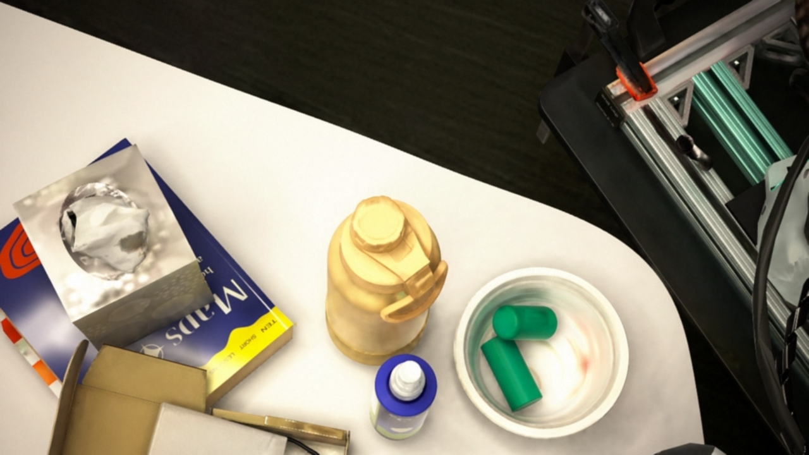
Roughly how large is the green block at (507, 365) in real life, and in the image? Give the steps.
Actual size ~ 6.9 cm
Opposite edges: (493, 337), (528, 406)
Size in the image = sqrt((528 - 493)**2 + (406 - 337)**2) = 77 px
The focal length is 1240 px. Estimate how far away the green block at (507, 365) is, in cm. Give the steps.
Distance from the camera = focal length * actual size / size in the image = 1240 * 6.9 / 77 = 111.1 cm
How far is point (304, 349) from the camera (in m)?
1.148
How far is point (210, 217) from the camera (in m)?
1.184
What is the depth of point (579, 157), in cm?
121.6
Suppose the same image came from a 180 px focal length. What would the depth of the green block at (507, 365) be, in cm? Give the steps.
Distance from the camera = focal length * actual size / size in the image = 180 * 6.9 / 77 = 16.1 cm
